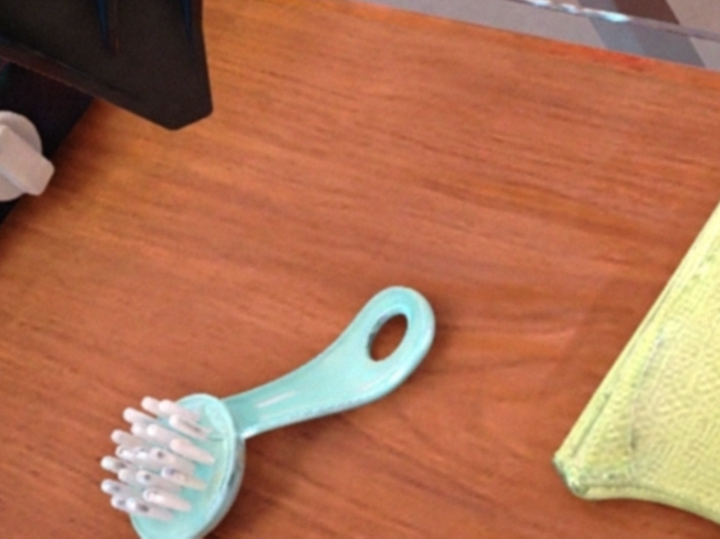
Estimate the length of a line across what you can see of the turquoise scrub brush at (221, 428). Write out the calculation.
True size: about 9.6 cm
Edge pixels: (119, 508), (404, 288)
Apparent size = sqrt((404 - 119)^2 + (508 - 288)^2) = 360 px
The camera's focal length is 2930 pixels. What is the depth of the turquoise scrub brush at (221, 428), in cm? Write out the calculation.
Distance from the camera = focal length * true size / apparent size = 2930 * 9.6 / 360 = 78.1 cm
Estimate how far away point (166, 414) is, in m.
0.754
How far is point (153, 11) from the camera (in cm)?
70.3
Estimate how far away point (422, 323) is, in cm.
76.2
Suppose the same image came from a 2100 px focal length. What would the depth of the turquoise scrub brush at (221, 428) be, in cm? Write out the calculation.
Distance from the camera = focal length * true size / apparent size = 2100 * 9.6 / 360 = 56.0 cm
